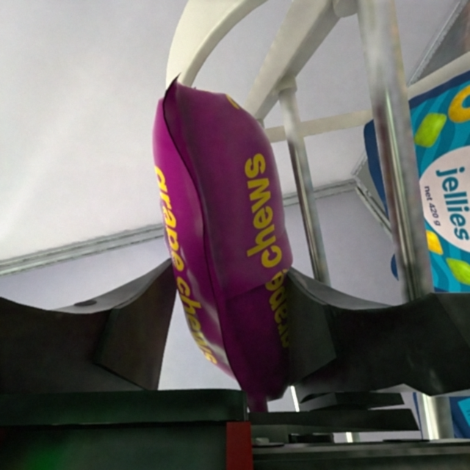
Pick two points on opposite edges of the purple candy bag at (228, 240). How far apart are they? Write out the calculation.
Real size ≈ 5.9 cm
Opposite edges: (167, 251), (286, 231)
Apparent size = √((286 - 167)² + (251 - 231)²) = 121 px
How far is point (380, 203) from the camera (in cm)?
52.3
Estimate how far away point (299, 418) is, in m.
0.064
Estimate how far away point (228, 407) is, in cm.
2.7
